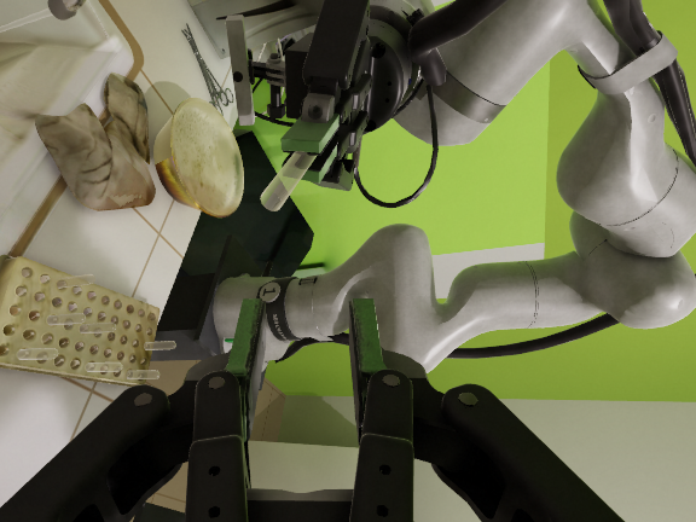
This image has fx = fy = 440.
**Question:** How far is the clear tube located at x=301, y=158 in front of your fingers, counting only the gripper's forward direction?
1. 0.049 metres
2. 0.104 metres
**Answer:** 2

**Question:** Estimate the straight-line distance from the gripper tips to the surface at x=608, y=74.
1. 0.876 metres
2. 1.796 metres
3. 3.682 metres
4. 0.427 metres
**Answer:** 4

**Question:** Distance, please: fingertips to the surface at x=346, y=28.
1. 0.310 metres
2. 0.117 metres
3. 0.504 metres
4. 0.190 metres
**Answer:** 4

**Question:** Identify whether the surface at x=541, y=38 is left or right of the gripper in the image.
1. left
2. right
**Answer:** 2

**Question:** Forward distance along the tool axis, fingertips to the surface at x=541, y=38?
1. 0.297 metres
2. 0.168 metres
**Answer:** 1

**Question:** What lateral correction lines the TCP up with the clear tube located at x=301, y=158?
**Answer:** Left by 0.005 metres

